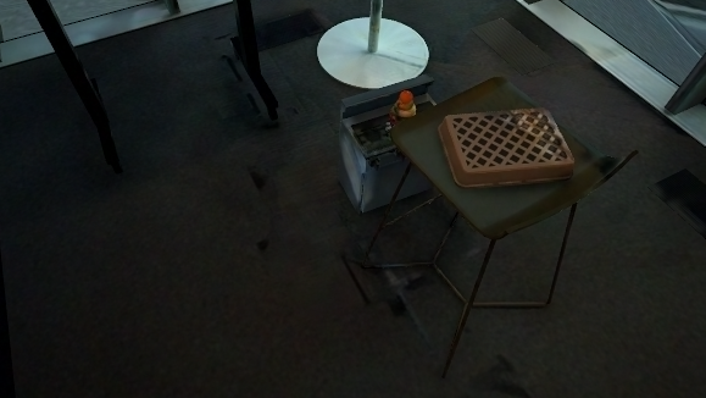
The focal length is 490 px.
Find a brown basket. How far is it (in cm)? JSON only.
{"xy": [529, 158], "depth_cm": 118.1}
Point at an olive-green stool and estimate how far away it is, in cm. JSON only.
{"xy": [501, 220], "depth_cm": 113.2}
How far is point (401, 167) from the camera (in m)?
1.85
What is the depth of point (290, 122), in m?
2.34
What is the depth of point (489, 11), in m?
2.85
